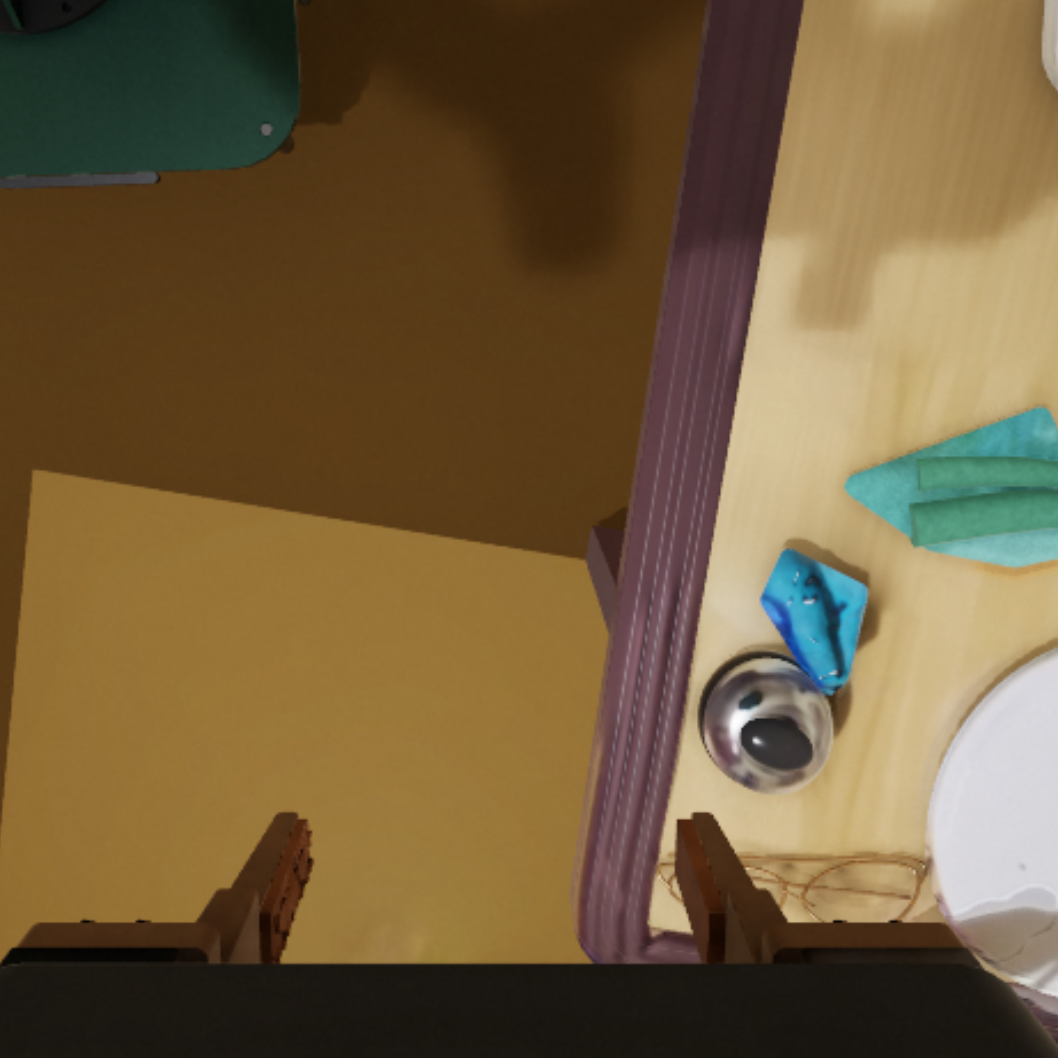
Give your best guess for how wide the small blue wrapper at (811,627) is.
Answer:
0.06 metres
what depth is the gold framed eyeglasses at (864,903) at
Answer:
0.60 metres
Find the depth of the small blue wrapper at (811,627).
Answer:
0.56 metres
